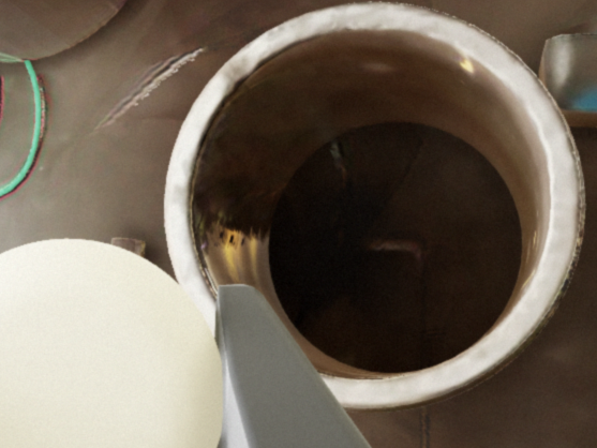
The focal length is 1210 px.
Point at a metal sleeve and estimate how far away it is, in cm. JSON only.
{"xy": [210, 191], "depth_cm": 36.9}
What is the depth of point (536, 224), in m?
0.39
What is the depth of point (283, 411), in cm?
7.2
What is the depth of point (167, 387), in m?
0.08
